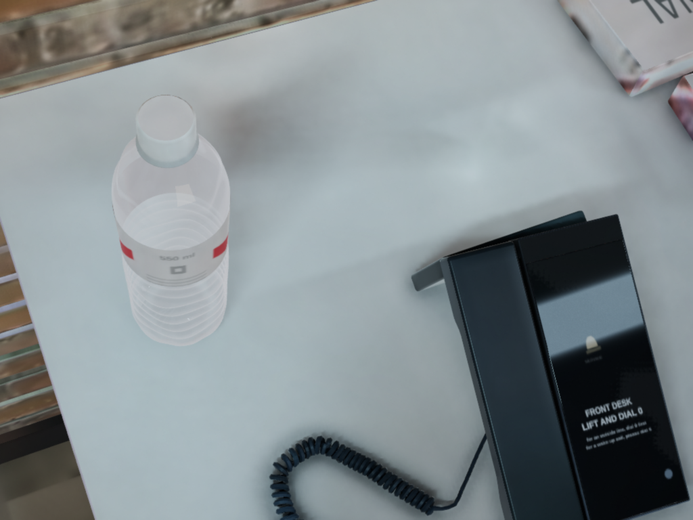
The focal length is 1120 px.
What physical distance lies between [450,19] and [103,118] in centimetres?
29.2

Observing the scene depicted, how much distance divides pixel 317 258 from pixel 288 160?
8.5cm

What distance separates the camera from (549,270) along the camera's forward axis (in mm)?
710

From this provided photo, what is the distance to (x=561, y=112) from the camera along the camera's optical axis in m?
0.885

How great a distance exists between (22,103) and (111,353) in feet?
0.709

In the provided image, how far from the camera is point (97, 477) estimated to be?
0.714m

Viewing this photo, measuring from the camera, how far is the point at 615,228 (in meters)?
0.723

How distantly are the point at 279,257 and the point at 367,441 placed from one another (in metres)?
0.148

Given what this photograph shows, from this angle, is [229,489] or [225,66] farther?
[225,66]

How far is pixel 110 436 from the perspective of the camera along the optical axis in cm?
72.7

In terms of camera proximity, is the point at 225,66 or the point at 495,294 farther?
the point at 225,66

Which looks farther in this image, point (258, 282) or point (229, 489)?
point (258, 282)

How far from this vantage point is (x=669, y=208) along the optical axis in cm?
85.3

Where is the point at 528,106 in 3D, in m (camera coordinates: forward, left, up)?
(0.885, -0.144, 0.121)

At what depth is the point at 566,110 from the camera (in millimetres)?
887

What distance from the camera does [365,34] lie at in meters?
0.901

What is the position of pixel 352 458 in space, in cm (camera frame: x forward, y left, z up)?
(72.5, -0.4, -12.8)

